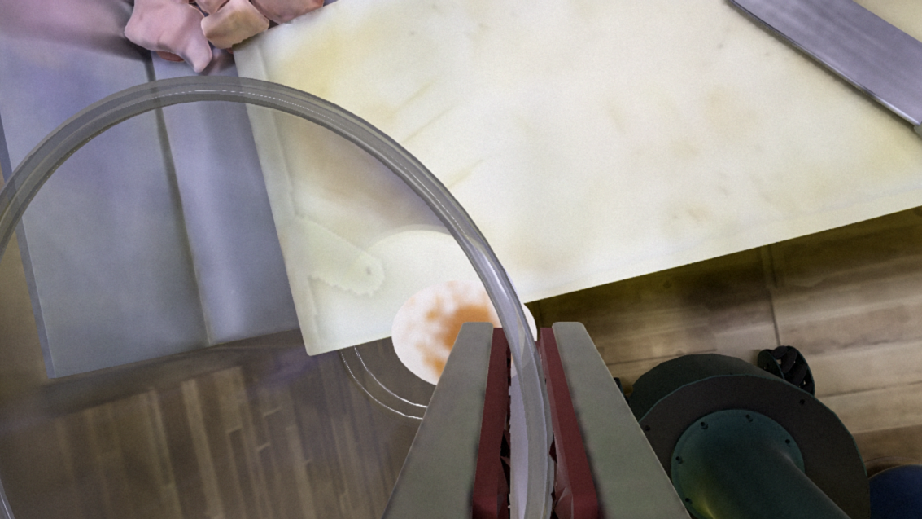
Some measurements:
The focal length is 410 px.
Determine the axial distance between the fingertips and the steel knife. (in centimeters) approx. 21.8 centimetres
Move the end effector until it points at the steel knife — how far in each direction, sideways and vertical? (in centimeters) 23.8 centimetres right / 10.2 centimetres up
